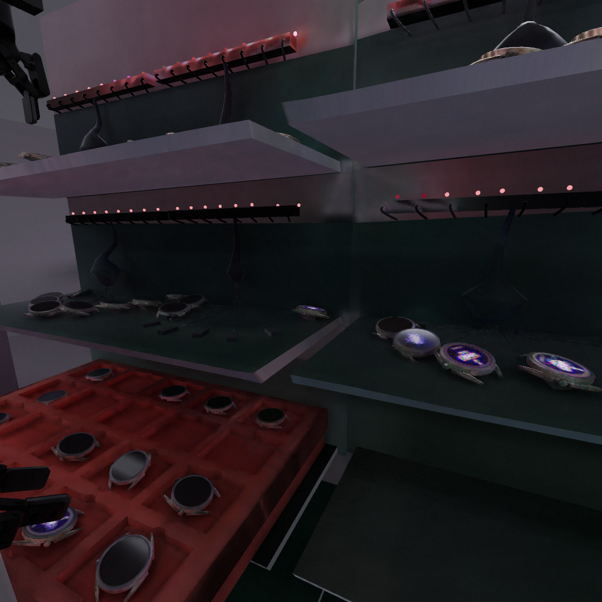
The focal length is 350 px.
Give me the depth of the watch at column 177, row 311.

535 mm

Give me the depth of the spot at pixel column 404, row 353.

349 mm

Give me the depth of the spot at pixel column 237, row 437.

515 mm

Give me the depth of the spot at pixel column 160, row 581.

308 mm

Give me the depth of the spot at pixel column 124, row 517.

364 mm

